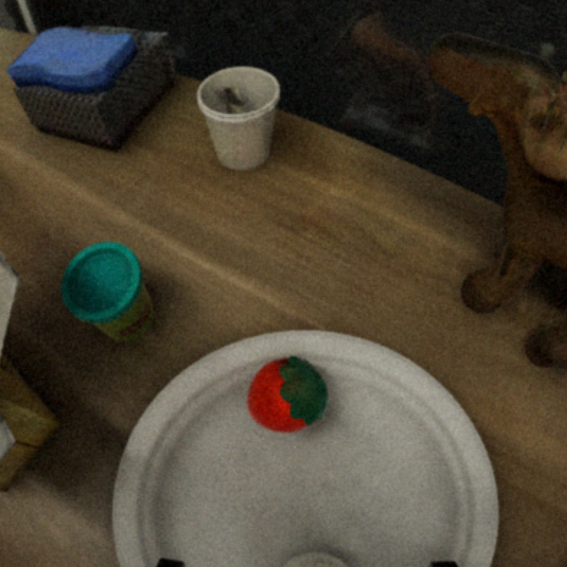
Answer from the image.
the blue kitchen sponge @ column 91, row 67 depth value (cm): 29
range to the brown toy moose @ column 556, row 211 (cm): 19
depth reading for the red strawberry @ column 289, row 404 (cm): 22
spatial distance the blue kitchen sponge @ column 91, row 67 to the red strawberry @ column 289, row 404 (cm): 29
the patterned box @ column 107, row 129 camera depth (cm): 33
